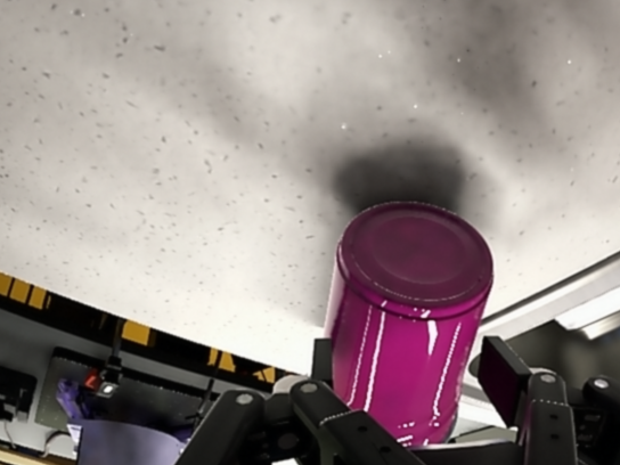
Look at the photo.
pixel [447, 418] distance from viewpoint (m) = 0.182
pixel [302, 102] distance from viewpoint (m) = 0.136
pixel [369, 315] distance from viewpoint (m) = 0.137
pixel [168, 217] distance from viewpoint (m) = 0.179
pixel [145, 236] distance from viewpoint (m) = 0.189
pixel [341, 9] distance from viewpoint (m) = 0.111
